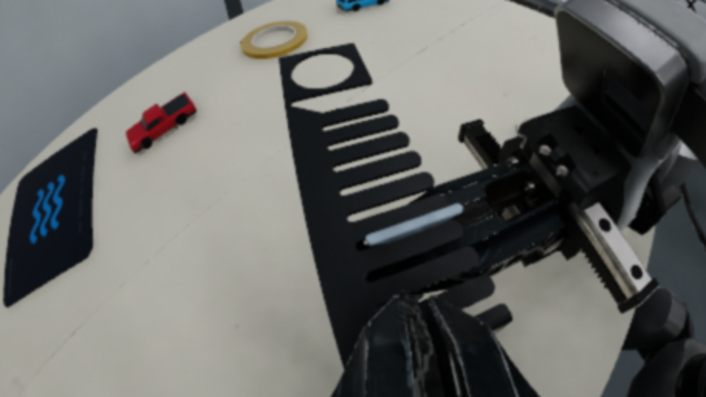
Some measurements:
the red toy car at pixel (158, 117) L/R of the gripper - Left
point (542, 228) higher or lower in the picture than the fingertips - Higher
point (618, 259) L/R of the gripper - Right
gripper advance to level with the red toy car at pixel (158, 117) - 28.8 centimetres
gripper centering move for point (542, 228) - 4.8 centimetres right, then 0.2 centimetres up
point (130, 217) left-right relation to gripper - Left
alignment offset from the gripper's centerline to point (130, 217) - 29.8 centimetres left, then 8.2 centimetres down
